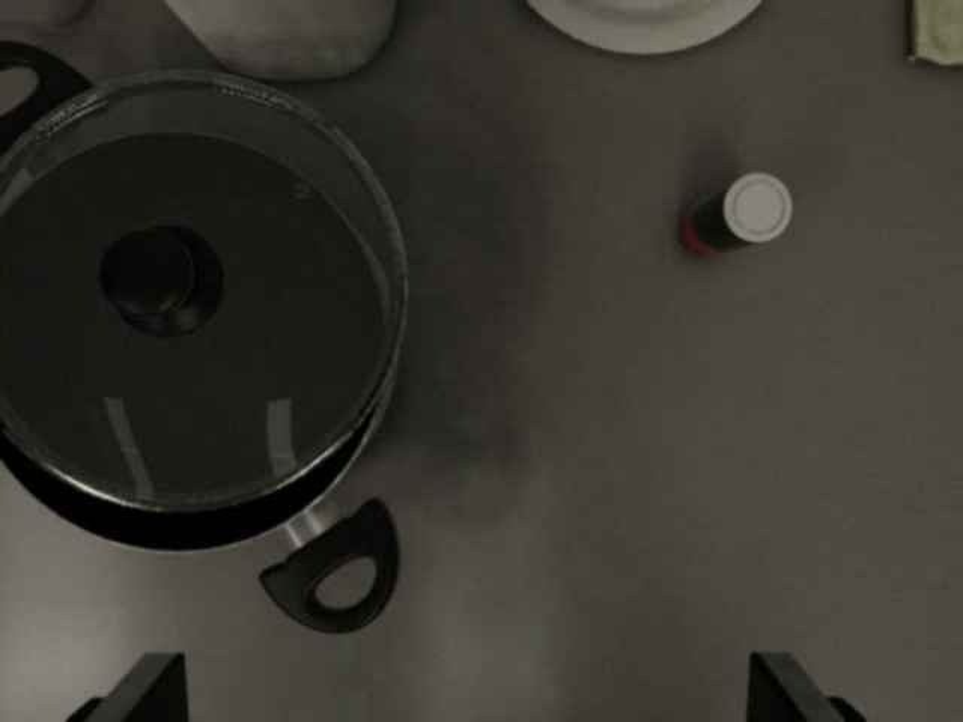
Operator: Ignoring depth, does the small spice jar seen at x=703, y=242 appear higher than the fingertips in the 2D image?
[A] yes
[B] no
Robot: A
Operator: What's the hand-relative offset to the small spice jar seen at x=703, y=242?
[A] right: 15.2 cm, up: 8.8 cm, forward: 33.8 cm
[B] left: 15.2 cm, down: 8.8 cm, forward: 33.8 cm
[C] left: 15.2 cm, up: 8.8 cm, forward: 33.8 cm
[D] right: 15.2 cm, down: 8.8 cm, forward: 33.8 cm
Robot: A
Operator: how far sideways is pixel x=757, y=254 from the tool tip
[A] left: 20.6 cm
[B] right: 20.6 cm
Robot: B
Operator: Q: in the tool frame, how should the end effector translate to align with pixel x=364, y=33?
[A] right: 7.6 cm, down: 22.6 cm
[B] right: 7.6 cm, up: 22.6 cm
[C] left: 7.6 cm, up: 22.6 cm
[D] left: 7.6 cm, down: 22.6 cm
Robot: C
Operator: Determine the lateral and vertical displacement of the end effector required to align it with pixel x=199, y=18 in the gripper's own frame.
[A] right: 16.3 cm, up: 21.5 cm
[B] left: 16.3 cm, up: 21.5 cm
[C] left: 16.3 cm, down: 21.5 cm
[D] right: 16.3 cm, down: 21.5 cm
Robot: B
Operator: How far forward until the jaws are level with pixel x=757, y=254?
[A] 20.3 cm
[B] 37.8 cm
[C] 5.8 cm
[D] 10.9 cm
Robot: B
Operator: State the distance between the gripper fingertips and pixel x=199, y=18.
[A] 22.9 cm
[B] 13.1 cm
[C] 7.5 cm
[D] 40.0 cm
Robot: D
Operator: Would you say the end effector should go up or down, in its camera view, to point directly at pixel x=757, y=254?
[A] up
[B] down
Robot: A
